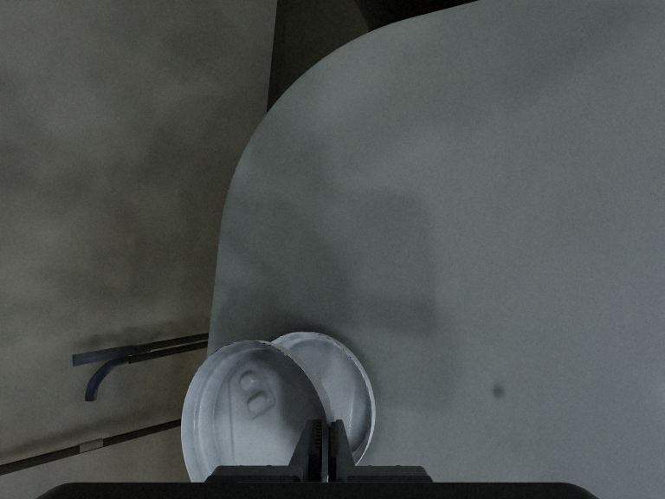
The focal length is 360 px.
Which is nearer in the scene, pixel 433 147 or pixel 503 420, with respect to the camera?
pixel 503 420

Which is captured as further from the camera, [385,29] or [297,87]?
[297,87]

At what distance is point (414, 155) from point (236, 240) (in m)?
0.155

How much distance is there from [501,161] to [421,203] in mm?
53

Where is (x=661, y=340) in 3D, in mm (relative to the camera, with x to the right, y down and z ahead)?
(161, 45, 177)

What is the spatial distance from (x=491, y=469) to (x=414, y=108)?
22.5cm

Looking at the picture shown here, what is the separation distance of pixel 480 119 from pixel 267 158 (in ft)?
0.529

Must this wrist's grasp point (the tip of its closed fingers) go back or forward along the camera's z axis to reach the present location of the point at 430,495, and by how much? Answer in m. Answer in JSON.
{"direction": "back", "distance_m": 0.082}

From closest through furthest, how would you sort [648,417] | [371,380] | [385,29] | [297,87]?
[648,417] → [371,380] → [385,29] → [297,87]

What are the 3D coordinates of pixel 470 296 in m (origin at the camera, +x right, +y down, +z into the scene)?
(0.083, 0.028, 0.216)

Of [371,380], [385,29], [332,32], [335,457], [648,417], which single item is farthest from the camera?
[332,32]

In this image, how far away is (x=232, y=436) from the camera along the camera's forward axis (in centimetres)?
20.7

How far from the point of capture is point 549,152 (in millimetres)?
209

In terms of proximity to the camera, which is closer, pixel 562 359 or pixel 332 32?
pixel 562 359

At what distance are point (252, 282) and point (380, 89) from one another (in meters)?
0.173

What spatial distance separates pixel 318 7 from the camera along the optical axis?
1.605 metres

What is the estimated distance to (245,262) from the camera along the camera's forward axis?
0.291m

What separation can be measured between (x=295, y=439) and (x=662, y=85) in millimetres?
268

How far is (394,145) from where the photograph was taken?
0.250 metres

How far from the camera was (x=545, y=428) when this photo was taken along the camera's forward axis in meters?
0.192

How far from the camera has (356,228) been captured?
0.254 metres

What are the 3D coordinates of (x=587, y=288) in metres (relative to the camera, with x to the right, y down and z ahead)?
(0.136, 0.021, 0.192)

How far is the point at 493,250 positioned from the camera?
21.4 cm

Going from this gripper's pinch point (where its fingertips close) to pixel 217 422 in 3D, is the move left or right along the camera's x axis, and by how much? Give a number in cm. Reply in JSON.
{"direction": "left", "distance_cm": 6.4}

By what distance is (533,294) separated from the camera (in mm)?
203

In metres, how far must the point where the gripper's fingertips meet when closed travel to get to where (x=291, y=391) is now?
0.037

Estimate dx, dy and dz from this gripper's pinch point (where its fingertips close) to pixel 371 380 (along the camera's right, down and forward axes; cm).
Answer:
(2.9, -0.5, 6.9)
